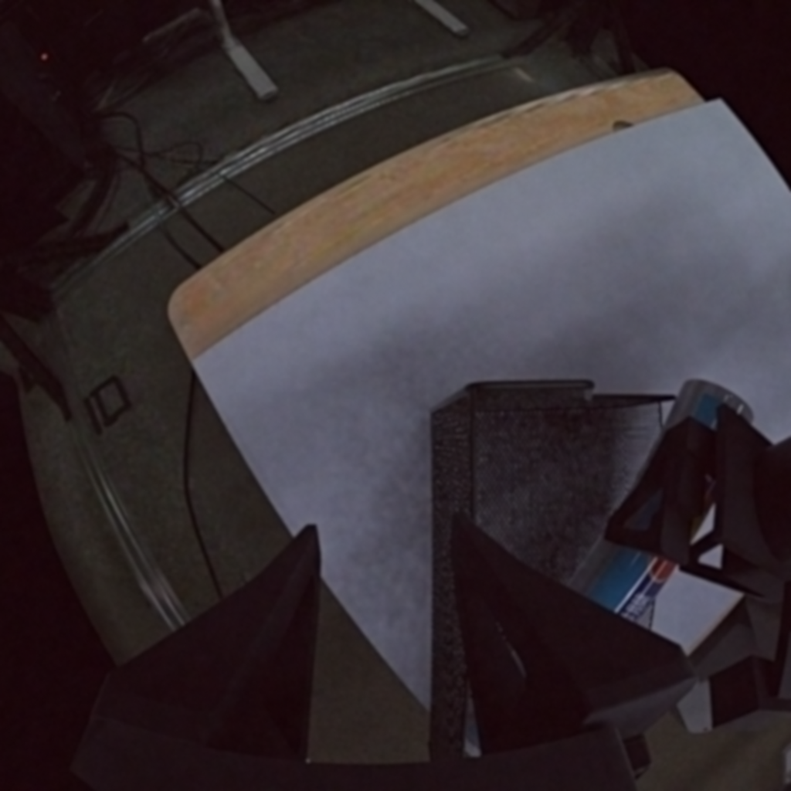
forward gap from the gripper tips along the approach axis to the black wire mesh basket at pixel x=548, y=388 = 2 inches
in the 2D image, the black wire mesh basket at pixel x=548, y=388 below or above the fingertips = above
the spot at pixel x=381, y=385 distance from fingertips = 8 inches
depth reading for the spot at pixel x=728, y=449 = 5 inches
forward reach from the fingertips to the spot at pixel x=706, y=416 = 3 inches
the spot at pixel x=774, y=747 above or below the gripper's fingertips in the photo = below
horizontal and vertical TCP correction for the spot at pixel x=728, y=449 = right: 6 inches; up: 0 inches
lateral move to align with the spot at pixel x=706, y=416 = right: 8 inches
